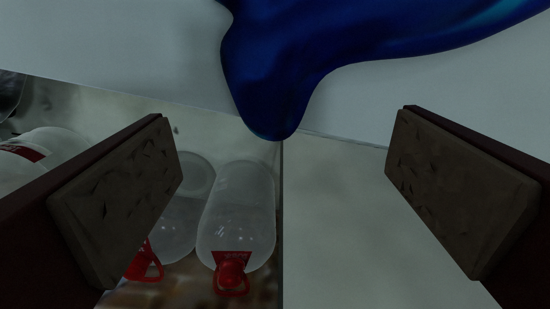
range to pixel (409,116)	61 mm
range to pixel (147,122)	61 mm
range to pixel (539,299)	33 mm
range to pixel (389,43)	112 mm
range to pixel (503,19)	104 mm
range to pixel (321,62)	115 mm
